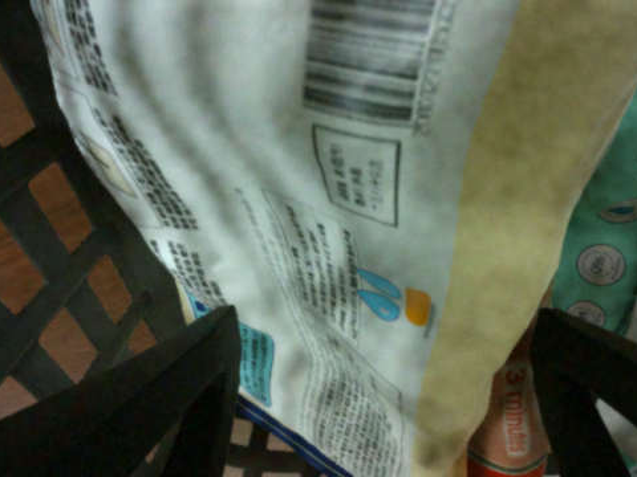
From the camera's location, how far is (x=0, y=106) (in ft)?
0.555

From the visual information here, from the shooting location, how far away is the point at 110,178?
10.6cm

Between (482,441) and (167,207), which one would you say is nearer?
(167,207)

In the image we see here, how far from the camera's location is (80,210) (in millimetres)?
202

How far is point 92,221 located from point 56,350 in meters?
0.193

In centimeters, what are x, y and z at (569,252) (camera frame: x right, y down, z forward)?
(7.5, 0.4, 11.8)

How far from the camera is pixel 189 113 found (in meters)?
0.069

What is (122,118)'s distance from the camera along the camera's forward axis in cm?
8.4

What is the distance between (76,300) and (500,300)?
0.411 feet

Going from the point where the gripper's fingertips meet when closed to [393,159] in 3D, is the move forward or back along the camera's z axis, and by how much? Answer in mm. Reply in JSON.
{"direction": "back", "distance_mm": 49}

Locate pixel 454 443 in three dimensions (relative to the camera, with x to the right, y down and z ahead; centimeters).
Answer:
(3.4, 5.0, 10.0)

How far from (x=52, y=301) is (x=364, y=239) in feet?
0.334

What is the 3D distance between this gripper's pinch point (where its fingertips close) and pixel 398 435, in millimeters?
38

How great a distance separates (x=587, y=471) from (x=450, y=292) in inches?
1.78

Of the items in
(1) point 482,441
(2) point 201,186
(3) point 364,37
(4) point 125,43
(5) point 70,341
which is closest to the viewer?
(3) point 364,37

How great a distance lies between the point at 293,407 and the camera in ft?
0.515

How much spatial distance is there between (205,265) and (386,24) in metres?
0.091

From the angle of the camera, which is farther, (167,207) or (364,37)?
(167,207)

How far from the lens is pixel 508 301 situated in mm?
66

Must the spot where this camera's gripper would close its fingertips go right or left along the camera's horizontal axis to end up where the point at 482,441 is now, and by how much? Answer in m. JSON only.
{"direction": "right", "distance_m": 0.038}

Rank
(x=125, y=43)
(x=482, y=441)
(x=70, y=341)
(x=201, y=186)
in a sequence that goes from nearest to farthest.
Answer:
1. (x=125, y=43)
2. (x=201, y=186)
3. (x=482, y=441)
4. (x=70, y=341)

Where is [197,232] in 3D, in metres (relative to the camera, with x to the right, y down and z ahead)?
(-0.031, -0.002, 0.111)

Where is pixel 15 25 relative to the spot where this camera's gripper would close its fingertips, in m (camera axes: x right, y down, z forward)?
(-0.089, -0.074, 0.010)

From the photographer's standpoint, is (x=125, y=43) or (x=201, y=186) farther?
(x=201, y=186)

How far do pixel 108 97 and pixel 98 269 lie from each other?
0.171 meters

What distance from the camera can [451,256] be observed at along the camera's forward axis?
0.199 feet

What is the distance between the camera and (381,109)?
0.149 feet
